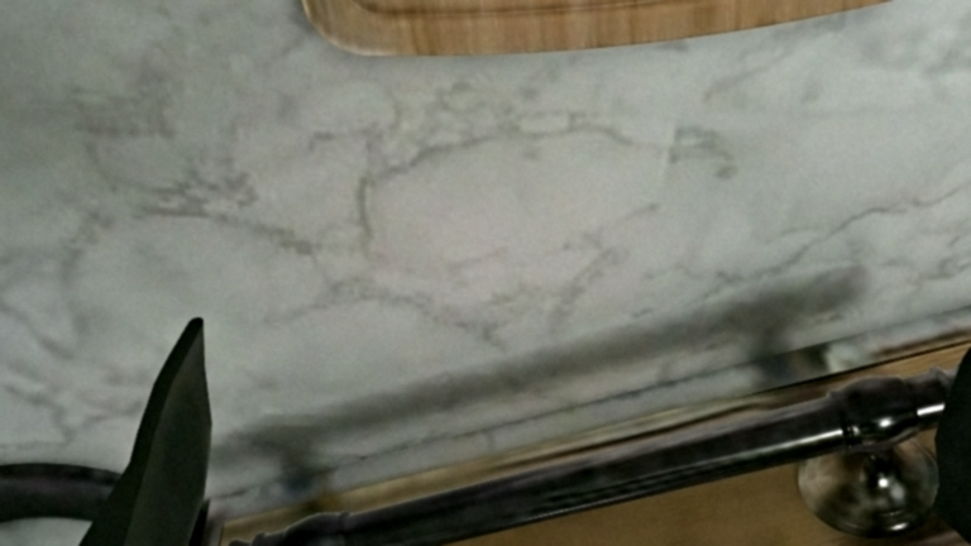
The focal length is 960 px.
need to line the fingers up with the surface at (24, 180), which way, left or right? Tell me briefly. left
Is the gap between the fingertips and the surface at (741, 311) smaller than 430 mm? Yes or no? Yes
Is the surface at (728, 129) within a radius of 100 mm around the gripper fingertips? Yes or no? No
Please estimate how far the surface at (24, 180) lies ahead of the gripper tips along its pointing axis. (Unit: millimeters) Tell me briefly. 231 mm along the approach axis.
